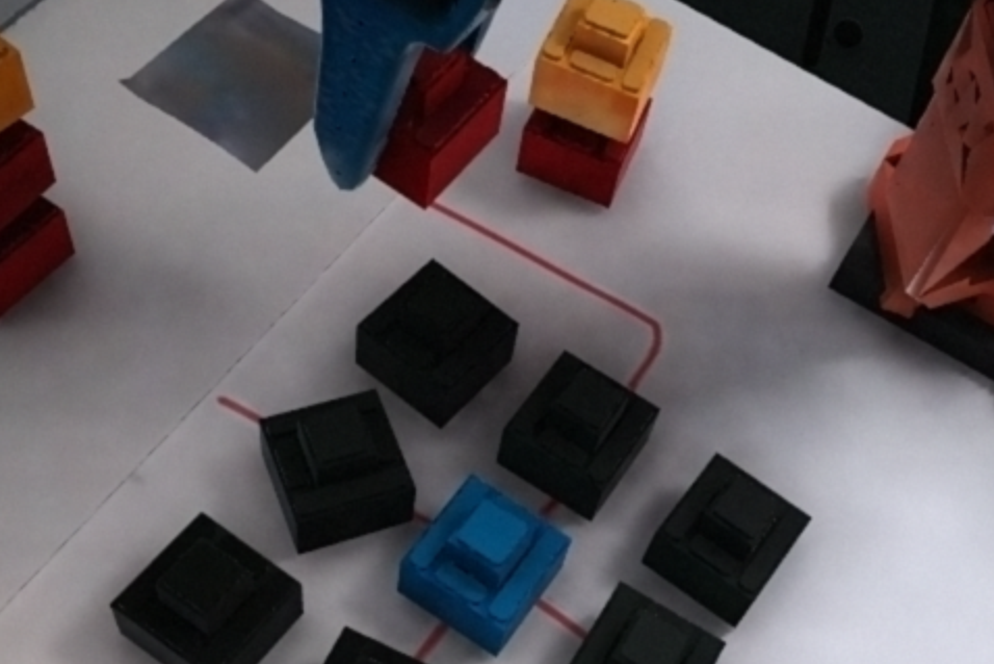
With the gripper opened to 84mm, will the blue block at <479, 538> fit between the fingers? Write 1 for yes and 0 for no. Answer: 1
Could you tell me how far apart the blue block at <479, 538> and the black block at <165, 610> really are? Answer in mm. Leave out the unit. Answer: 77
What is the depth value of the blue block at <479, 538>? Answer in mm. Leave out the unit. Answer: 342
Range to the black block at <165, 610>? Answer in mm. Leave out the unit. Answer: 328
